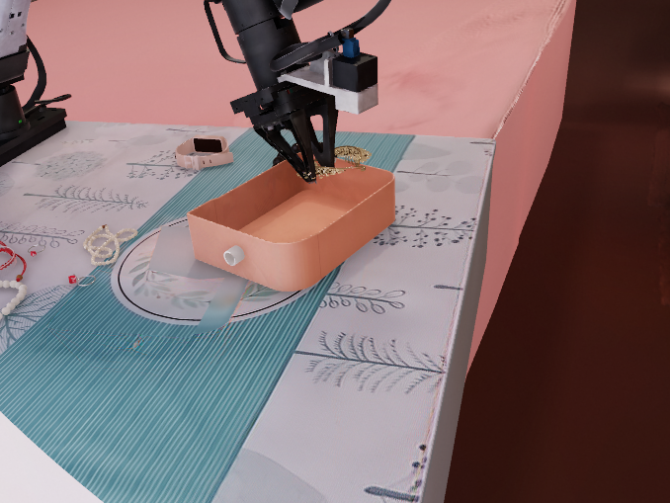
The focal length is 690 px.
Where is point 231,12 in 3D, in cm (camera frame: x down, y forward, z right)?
(-22.2, 63.7, -9.6)

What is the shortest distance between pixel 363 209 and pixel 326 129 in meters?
0.09

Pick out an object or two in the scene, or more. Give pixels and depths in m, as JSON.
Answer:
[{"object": "gold hair comb clip", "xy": [361, 155], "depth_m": 0.700}, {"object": "cream bead necklace", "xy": [91, 238], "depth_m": 0.732}, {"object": "white pearl bracelet", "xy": [11, 284], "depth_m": 0.659}, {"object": "pink fitness watch", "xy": [214, 159], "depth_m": 0.882}]

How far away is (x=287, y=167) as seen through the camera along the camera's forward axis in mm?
771

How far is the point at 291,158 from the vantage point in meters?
0.69

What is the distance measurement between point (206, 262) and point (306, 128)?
0.17m

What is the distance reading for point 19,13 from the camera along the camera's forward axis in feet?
2.74

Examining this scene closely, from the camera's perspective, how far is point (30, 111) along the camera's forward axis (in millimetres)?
999

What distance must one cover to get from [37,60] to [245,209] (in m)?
0.51

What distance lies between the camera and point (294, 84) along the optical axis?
2.124 ft

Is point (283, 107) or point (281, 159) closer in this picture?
point (283, 107)

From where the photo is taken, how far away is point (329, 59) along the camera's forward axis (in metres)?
0.59

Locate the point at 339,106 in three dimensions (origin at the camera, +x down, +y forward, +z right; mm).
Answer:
(-129, 610, 4)

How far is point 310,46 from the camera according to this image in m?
0.59

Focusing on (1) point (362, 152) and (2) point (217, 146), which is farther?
(2) point (217, 146)

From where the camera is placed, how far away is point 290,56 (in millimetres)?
601

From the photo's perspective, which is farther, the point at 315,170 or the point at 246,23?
the point at 315,170

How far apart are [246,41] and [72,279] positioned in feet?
0.92
